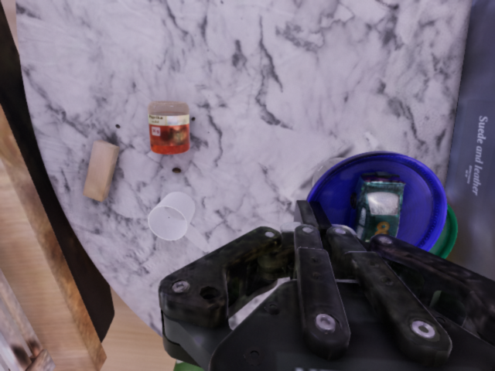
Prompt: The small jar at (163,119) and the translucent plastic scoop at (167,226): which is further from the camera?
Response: the translucent plastic scoop

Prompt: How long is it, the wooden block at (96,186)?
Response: about 7.7cm

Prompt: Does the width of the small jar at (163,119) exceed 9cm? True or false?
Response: false

